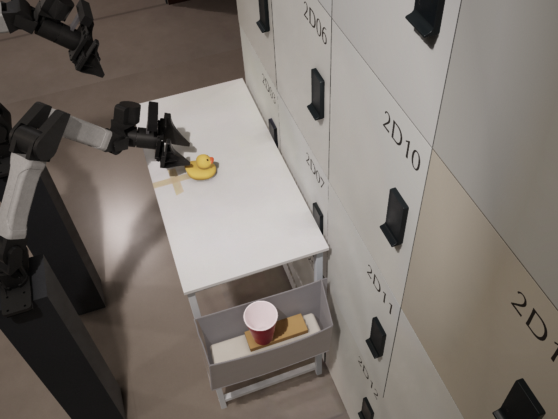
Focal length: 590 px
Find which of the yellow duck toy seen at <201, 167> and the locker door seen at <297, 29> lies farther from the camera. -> yellow duck toy
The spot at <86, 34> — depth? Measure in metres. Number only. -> 1.60
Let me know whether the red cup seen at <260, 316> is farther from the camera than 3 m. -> no
